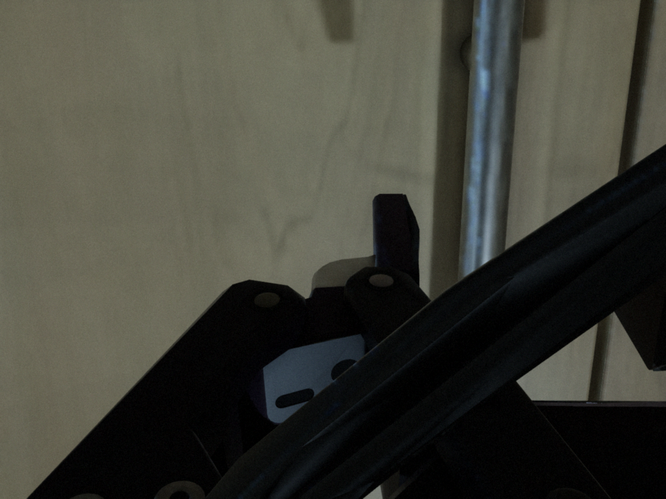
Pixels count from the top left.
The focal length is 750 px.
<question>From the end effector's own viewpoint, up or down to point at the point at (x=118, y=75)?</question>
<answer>up</answer>
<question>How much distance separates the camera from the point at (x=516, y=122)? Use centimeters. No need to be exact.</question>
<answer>22 cm</answer>
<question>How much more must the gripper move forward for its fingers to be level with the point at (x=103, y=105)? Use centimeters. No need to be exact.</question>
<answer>6 cm</answer>
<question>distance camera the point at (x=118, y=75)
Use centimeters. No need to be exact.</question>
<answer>21 cm</answer>
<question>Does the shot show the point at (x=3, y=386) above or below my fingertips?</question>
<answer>below</answer>
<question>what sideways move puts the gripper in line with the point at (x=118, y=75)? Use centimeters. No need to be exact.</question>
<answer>left 10 cm</answer>
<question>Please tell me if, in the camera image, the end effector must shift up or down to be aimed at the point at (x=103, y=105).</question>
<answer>up</answer>
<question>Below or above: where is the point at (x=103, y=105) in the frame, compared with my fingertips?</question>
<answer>above</answer>
